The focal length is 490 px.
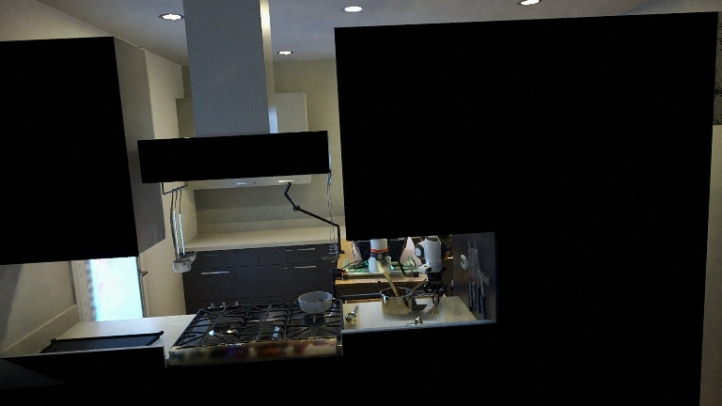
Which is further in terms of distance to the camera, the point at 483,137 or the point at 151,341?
the point at 151,341

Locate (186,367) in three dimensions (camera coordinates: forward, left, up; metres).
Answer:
(2.091, 0.742, -0.702)

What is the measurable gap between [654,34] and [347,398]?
199.0 centimetres

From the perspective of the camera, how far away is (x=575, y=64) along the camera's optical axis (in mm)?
2001

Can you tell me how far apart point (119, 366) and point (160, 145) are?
0.95 m

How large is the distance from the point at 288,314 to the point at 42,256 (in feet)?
3.78

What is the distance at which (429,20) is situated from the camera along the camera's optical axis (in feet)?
11.22

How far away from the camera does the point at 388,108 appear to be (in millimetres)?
1986

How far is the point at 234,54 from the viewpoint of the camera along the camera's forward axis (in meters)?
1.93

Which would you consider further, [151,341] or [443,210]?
[151,341]

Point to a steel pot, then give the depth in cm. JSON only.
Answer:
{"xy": [395, 306], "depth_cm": 252.5}

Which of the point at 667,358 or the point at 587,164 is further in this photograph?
the point at 667,358

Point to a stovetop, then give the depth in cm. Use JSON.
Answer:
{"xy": [285, 322], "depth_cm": 245.0}

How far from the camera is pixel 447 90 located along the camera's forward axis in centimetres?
198.8

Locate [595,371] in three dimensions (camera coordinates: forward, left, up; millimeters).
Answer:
(2190, -1045, -752)

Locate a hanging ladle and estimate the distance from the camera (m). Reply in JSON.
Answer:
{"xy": [180, 267], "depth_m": 2.206}

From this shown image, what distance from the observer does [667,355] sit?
2198 millimetres

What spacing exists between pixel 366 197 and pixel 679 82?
1.38m

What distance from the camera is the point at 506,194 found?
6.756 feet

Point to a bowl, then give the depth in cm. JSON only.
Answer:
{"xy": [310, 305], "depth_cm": 248.7}

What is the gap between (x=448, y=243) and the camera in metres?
4.61
